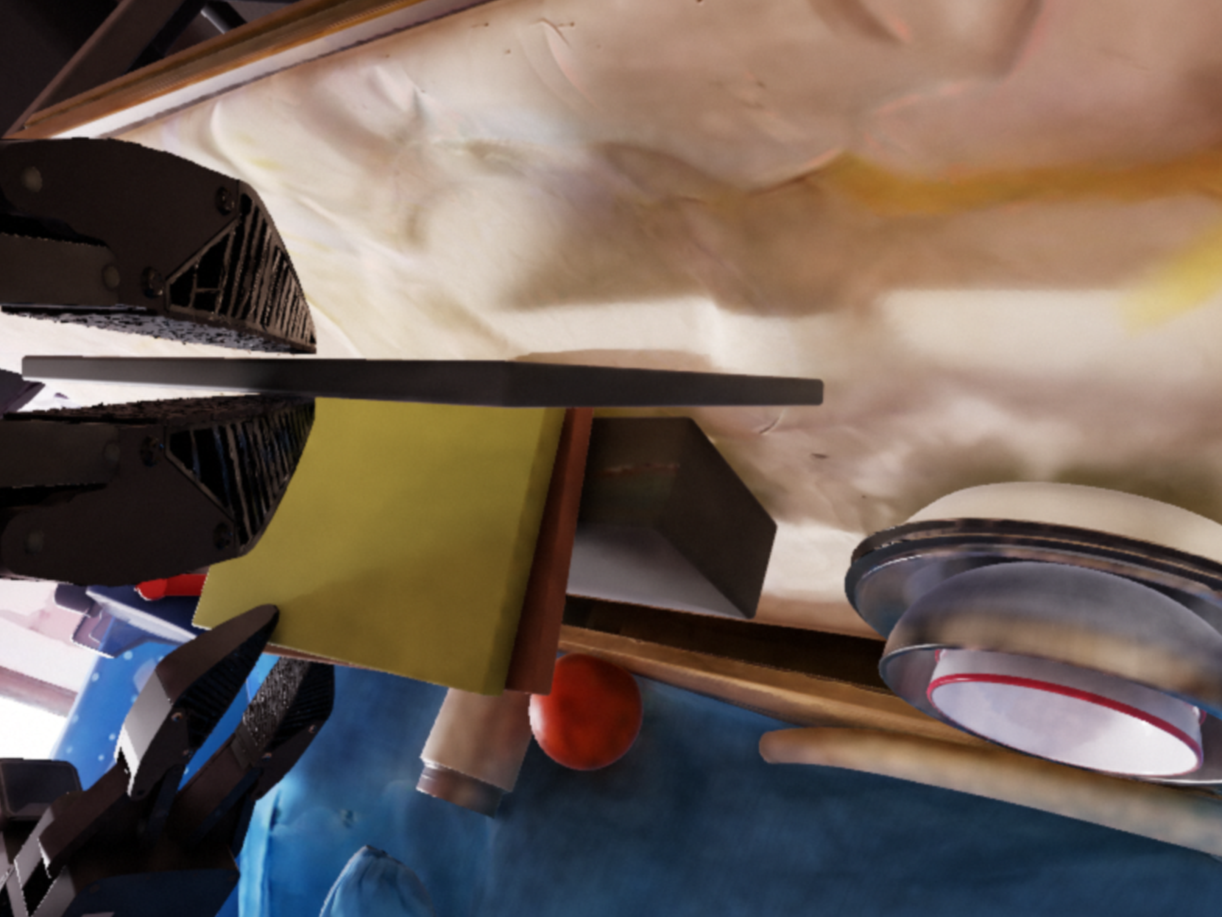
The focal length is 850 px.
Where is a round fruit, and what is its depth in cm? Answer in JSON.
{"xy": [589, 690], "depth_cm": 50.7}
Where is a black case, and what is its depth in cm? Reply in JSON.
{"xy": [663, 552], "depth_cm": 34.8}
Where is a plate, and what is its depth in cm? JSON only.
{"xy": [1177, 531], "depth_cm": 26.1}
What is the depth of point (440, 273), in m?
0.326
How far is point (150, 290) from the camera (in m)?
0.123
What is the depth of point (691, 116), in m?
0.196
